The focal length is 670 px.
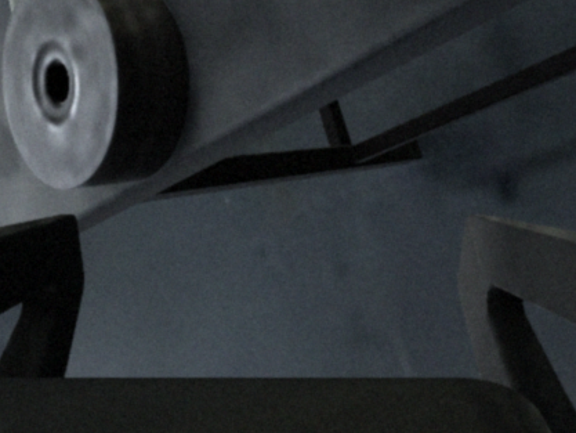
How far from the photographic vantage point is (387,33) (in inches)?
9.14

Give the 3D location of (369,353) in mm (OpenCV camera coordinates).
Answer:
(113, 191, 944)

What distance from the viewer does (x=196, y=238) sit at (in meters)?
1.148

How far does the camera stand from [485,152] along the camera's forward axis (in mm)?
797

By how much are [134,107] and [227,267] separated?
84.2cm

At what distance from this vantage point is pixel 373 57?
9.48 inches

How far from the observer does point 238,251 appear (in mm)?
1086

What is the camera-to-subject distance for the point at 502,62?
2.528 feet

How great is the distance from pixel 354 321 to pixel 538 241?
87.9 centimetres

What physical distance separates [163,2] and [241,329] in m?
0.855

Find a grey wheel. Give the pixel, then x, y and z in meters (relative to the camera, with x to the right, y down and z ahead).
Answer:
(129, 87), at (-0.066, -0.053, 0.273)

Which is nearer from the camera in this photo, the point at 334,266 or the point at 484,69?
the point at 484,69

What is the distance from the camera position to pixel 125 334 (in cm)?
132.5

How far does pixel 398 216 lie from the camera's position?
88.5cm

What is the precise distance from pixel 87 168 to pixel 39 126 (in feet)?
0.140

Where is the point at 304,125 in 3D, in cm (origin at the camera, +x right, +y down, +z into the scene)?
(2.4, -13.1, 96.5)

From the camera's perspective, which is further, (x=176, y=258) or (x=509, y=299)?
(x=176, y=258)

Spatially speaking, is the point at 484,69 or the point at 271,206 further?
the point at 271,206
